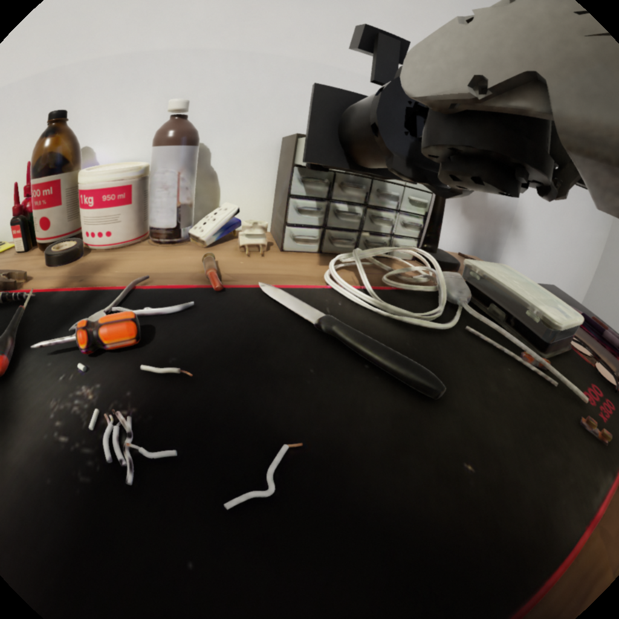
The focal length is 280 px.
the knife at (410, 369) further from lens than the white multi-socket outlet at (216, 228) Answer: No
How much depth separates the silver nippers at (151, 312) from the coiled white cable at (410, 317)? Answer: Around 55 millimetres, I think.
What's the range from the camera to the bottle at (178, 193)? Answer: 311 millimetres, roughly.
